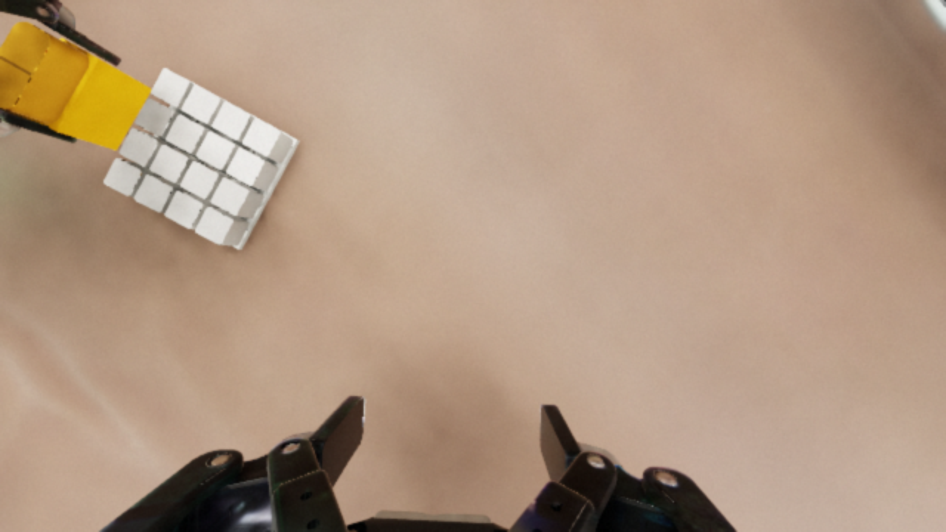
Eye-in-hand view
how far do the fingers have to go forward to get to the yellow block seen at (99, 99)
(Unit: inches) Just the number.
2.9

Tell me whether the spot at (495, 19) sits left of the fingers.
No

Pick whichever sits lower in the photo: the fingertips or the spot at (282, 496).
The spot at (282, 496)

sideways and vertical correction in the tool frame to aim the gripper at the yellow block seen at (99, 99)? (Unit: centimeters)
28.3 to the left / 20.3 up

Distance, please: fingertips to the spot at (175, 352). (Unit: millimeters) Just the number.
338

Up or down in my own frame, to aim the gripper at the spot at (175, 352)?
down

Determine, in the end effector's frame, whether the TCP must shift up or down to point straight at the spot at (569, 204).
up

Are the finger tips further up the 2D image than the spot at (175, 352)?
No

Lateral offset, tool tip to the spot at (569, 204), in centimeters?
10.9 to the right

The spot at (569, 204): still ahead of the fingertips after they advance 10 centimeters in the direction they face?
Yes

